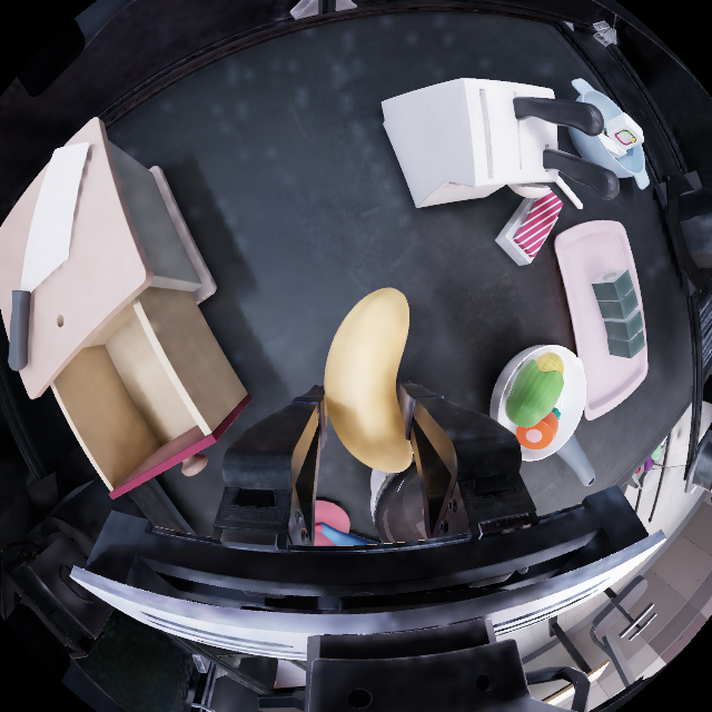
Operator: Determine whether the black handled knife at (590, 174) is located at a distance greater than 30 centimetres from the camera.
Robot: nope
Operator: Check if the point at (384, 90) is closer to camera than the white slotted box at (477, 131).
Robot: nope
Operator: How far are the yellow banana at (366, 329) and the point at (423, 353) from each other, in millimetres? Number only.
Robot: 141
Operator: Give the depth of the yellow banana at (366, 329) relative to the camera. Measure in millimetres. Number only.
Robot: 128
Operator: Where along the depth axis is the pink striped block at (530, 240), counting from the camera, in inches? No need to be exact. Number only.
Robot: 9
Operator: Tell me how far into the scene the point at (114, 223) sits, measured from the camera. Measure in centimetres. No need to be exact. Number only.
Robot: 12
